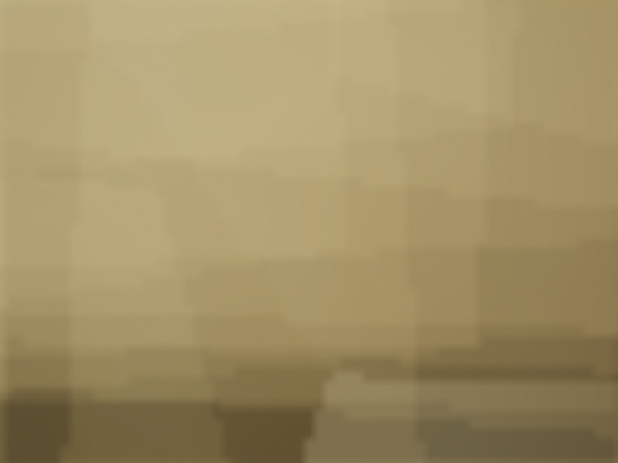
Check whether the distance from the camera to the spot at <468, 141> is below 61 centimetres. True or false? false
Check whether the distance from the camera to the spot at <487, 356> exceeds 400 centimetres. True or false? false
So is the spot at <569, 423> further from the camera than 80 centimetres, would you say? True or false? true
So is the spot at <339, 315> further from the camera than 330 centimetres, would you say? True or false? false
